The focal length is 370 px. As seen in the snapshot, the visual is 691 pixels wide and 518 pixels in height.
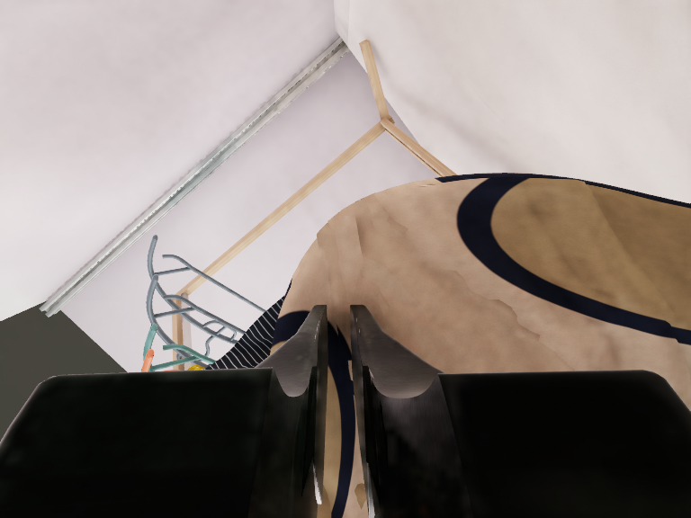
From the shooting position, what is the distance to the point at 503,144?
42.0cm

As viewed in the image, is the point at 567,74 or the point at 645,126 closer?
the point at 645,126

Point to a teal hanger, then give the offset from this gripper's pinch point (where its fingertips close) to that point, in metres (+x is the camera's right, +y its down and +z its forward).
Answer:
(166,365), offset (-0.192, 0.100, 0.267)

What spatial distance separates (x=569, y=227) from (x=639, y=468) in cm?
12.8

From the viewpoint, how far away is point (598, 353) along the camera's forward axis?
0.461 ft

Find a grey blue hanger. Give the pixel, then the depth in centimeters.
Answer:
(173, 256), 51.2 centimeters

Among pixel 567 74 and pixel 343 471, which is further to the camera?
pixel 567 74

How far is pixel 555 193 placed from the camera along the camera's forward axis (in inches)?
5.32

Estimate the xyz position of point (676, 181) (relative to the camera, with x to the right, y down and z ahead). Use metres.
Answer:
(0.206, -0.049, 0.234)

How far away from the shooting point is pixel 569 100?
0.269 m

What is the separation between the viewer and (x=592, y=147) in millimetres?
284

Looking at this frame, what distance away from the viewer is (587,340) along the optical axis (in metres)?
0.139

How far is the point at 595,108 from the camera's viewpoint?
252 mm

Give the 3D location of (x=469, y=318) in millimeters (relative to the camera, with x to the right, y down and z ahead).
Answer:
(49, 24, 149)

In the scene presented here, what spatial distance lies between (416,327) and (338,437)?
0.057m

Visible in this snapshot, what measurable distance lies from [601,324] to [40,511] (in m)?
0.162

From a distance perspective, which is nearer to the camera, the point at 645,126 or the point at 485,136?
the point at 645,126

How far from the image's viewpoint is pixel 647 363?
0.472 ft

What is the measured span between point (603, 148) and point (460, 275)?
21.1cm

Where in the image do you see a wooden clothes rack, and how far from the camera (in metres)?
(229, 254), 0.738 metres
